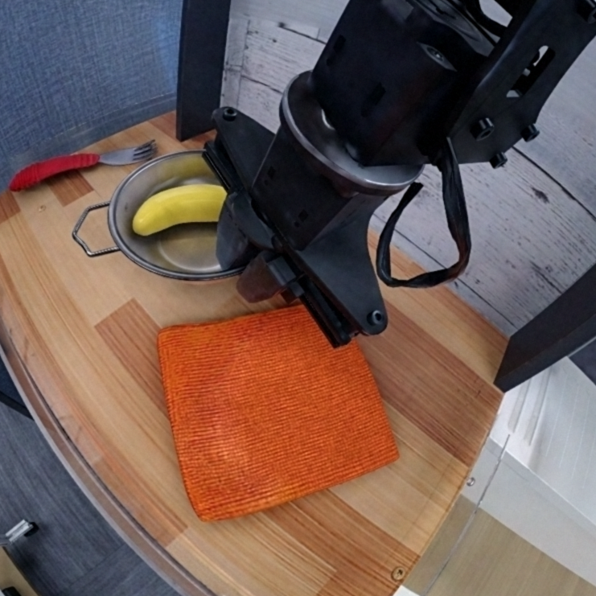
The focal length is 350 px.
- The orange cloth seen at (273, 394) and the fork seen at (30, 173): how much farther off is the second one?
a. 1.4 cm
b. 5.3 cm
c. 2.2 cm
d. 3.4 cm
- d.
- Pixel (133, 445) and pixel (439, 329): how much farther off is the second one?
a. 7.9 cm
b. 16.6 cm
c. 3.7 cm
d. 1.8 cm
- a.
- Pixel (371, 323) and pixel (103, 475): how much farther off is the second one?
a. 2.7 cm
b. 5.2 cm
- a.
- Pixel (348, 93) and pixel (419, 327): how much farther off is the second one?
a. 16.4 cm
b. 31.4 cm
c. 60.1 cm
- a.
- Pixel (290, 550) and the yellow banana seen at (200, 206): how much farther off is the second one?
a. 4.7 cm
b. 2.7 cm
- a.
- how far is it the fork seen at (30, 173) to the orange cloth seen at (273, 394)
a. 14.0 cm
b. 25.6 cm
- b.
- How far apart are pixel (419, 327) and the yellow banana seen at (200, 206) in real space, point to point?
a. 3.7 cm
b. 7.7 cm
c. 33.3 cm
d. 16.0 cm
- d.
